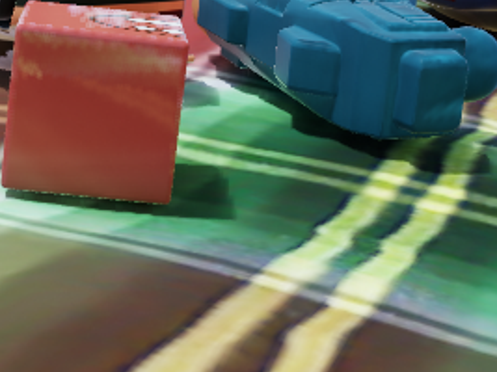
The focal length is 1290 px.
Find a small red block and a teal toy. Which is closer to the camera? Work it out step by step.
Small red block: pixel (71, 127), depth ≈ 12.9 cm
Teal toy: pixel (296, 30), depth ≈ 16.7 cm
Depths: 12.9 < 16.7
Closer: small red block
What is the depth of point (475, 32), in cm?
16.8
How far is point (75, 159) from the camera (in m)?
0.130
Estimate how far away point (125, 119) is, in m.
0.129
